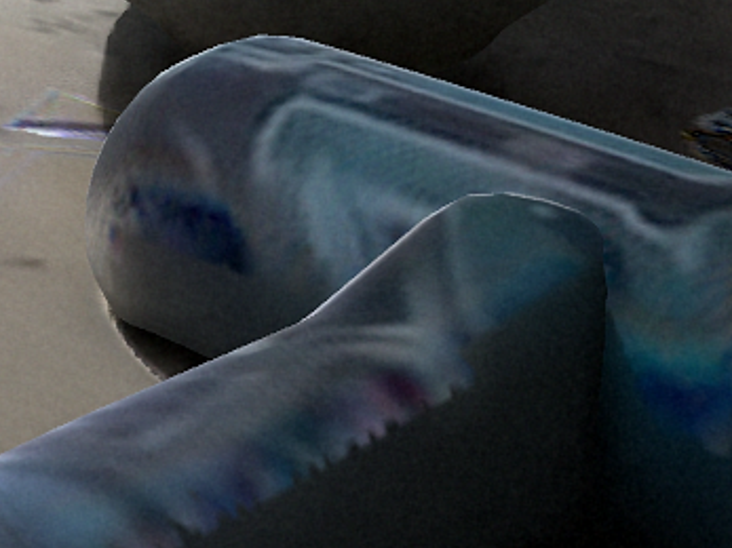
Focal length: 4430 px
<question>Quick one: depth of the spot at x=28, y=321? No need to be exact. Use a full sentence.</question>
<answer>The distance from the camera to the spot at x=28, y=321 is 59 centimeters.</answer>
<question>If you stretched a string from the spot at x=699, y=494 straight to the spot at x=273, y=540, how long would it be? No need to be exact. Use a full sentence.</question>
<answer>A string stretched from the spot at x=699, y=494 to the spot at x=273, y=540 would measure 6 centimeters.</answer>
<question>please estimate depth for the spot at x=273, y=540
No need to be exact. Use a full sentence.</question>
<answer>The estimated depth of the spot at x=273, y=540 from the camera is 48 centimeters.</answer>
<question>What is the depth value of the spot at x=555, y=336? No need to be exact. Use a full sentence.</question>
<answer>The distance from the camera to the spot at x=555, y=336 is 52 centimeters.</answer>
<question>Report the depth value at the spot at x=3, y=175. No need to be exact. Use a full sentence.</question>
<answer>From where the picture was taken, the spot at x=3, y=175 is about 63 centimeters away.</answer>
